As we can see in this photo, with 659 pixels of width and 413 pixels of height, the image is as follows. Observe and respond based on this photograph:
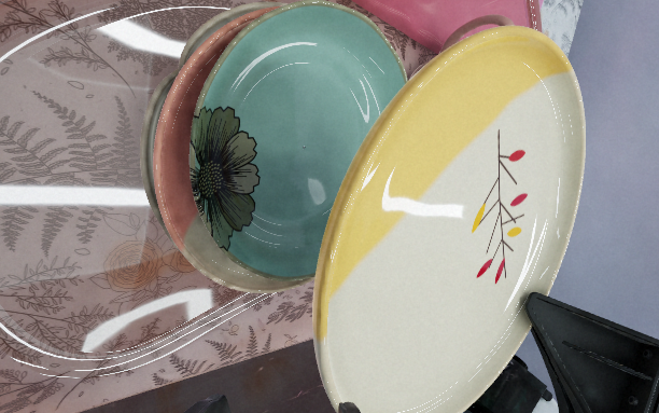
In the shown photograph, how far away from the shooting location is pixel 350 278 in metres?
0.17

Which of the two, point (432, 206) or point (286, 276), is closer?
point (432, 206)

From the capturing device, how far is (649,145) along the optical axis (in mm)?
629

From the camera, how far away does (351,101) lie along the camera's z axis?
0.34 metres

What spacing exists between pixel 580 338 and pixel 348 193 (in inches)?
8.73

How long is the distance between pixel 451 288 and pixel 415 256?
0.04 m

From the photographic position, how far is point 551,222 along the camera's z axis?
27.6cm

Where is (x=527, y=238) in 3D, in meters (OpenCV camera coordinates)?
(0.126, 0.021, 0.266)

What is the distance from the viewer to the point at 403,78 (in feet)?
1.09

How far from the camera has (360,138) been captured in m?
0.35

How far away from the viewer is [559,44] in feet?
2.10

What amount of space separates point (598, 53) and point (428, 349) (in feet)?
2.21

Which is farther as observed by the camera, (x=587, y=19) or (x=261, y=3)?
(x=587, y=19)

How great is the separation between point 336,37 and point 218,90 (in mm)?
101

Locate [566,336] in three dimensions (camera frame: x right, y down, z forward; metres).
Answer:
(0.154, 0.085, 0.269)

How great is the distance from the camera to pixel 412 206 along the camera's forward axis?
0.18 meters

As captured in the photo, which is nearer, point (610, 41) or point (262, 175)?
point (262, 175)

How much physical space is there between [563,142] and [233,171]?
211 mm

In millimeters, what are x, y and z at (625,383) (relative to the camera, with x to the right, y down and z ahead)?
(187, 112, 263)

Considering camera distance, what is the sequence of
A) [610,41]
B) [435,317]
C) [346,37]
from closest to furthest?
[435,317], [346,37], [610,41]

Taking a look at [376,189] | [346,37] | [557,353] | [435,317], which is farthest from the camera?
[346,37]

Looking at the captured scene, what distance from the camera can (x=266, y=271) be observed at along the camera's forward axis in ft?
0.98

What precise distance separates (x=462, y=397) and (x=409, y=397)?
48 millimetres
